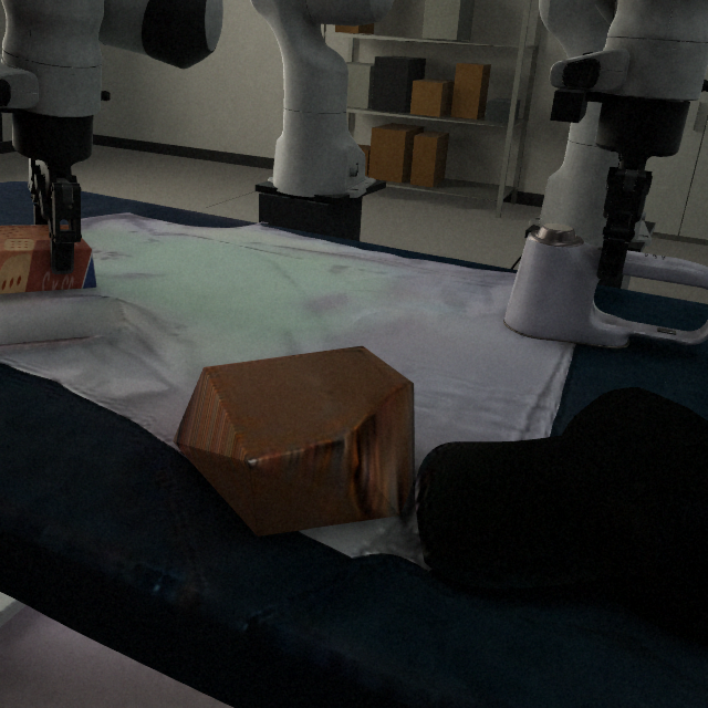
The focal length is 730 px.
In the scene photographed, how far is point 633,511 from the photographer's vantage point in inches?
15.34

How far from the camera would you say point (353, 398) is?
18.74 inches

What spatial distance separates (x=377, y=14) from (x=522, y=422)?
0.841 metres

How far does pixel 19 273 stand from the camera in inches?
29.47

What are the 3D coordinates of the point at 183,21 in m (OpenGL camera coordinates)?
(-0.165, 0.321, -0.701)

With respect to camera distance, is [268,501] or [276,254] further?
[276,254]

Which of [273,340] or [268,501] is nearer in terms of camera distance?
[268,501]

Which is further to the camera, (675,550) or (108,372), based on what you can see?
(108,372)

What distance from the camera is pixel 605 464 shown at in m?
0.418

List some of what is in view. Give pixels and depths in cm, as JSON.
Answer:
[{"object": "white handheld appliance", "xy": [558, 274], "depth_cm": 71.5}, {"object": "brown box", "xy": [305, 441], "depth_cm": 42.0}, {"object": "black cap", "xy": [547, 518], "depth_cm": 41.4}]

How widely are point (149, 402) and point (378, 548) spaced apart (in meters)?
0.239

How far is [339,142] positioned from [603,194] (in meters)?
0.460

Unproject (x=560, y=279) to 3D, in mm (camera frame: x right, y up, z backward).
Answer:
(204, 74, -716)

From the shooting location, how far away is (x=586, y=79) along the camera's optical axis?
0.642 m

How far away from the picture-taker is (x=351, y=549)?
423 mm

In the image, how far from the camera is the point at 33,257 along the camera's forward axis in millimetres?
749

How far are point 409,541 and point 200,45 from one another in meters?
0.547

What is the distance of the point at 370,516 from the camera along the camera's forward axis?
44.7cm
